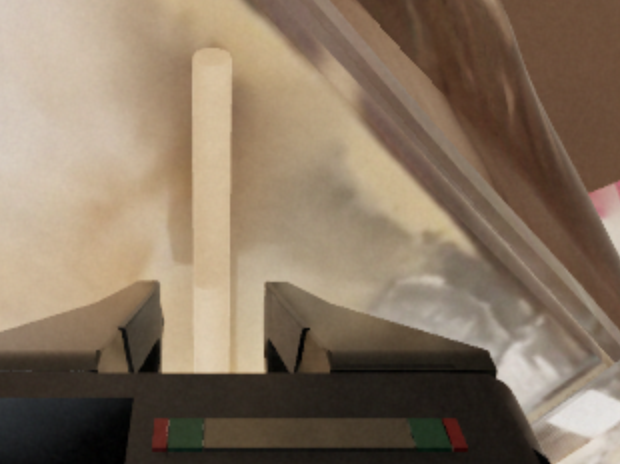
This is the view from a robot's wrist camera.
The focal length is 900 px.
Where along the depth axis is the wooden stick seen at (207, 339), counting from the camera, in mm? 208
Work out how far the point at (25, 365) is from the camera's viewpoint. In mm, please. 107
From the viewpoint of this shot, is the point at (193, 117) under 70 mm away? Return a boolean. False
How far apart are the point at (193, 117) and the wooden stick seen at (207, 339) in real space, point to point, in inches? 2.3
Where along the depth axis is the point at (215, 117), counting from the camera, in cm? 16.8
